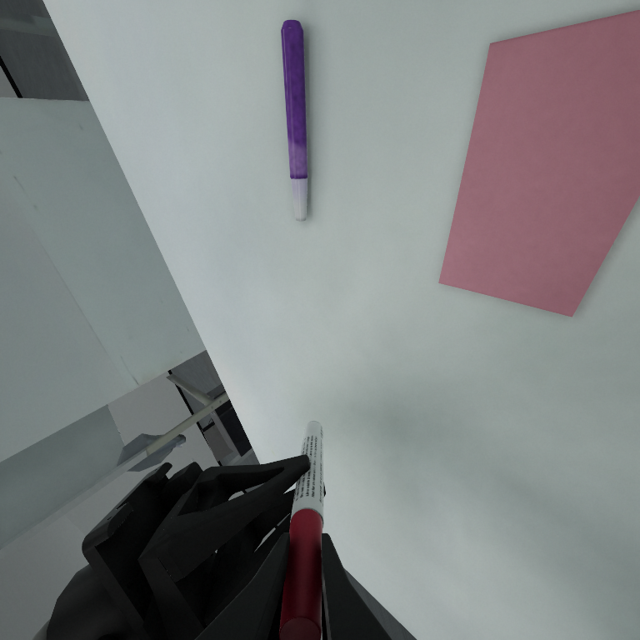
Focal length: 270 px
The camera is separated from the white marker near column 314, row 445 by 18.9 cm.
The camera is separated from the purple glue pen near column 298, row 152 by 21.5 cm.
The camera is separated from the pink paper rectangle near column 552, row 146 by 12.7 cm.
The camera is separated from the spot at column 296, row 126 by 20.4 cm.
